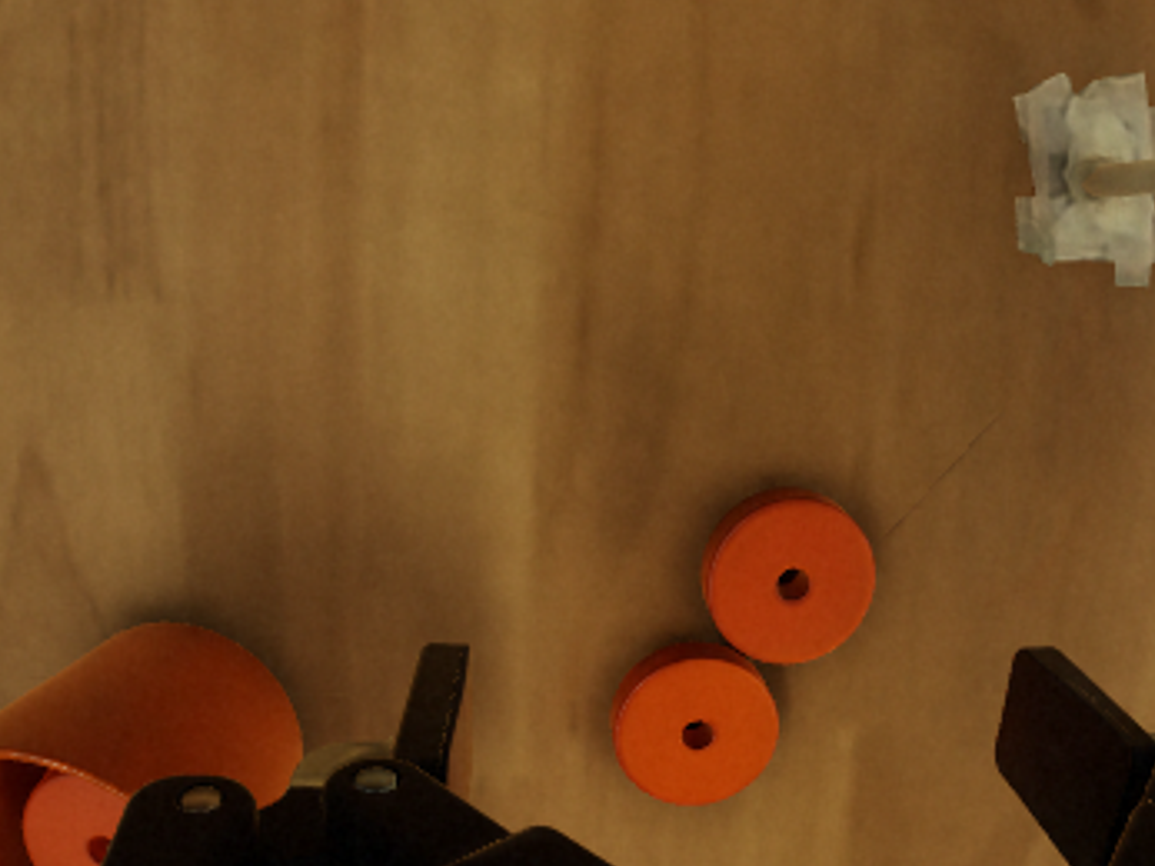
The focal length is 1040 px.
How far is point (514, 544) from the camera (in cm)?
22.0
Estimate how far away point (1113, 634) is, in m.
0.23
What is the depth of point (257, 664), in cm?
22.2
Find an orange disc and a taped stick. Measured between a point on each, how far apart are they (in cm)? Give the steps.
Orange disc: at (800, 607), depth: about 21.4 cm
Taped stick: at (1076, 201), depth: about 19.6 cm
Gap across the image: about 10.6 cm
Depth gap = 21.4 - 19.6 = 1.8 cm
Straight-line distance = sqrt(gap across the image^2 + depth gap^2) = sqrt(10.6^2 + 1.8^2) = 10.8 cm
